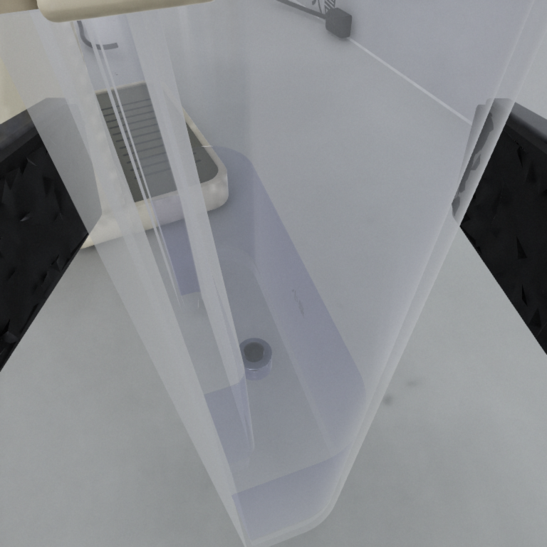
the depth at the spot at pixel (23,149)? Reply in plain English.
67 millimeters from the camera.
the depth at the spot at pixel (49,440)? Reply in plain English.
280 millimeters from the camera.
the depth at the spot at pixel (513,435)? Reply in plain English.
287 millimeters from the camera.
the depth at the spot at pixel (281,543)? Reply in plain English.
247 millimeters from the camera.
